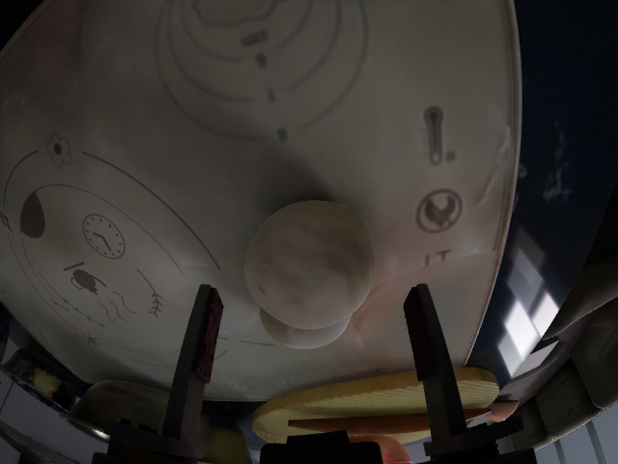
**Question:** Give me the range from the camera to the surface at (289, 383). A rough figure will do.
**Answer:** Roughly 0.28 m.

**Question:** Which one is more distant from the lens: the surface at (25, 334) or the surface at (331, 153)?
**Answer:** The surface at (25, 334).

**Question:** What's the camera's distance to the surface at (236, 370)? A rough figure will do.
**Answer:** Roughly 0.26 m.

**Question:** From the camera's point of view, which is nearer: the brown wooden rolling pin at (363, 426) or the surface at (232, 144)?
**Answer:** The surface at (232, 144).

